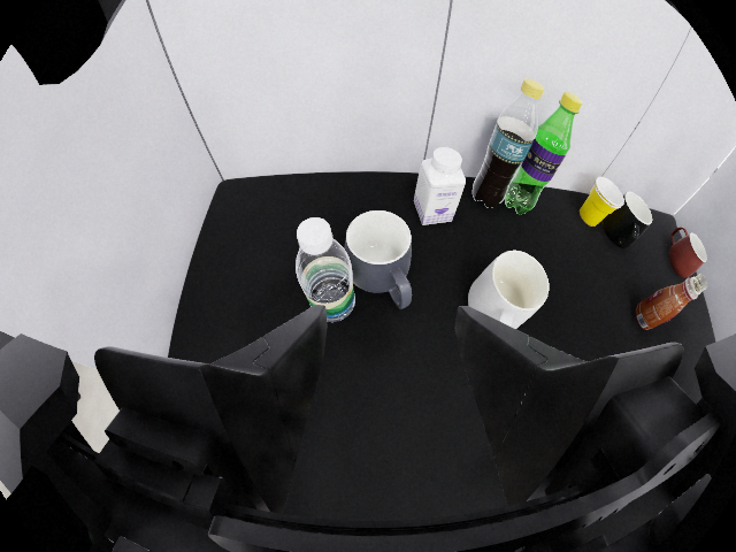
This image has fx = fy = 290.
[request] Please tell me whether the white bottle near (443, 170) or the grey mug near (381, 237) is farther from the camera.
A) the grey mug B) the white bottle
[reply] A) the grey mug
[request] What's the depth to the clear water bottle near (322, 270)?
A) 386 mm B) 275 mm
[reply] B) 275 mm
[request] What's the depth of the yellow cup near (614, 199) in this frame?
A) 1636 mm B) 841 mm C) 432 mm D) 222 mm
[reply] C) 432 mm
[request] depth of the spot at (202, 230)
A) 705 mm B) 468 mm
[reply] B) 468 mm
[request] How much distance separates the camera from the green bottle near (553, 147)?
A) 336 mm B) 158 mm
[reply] A) 336 mm
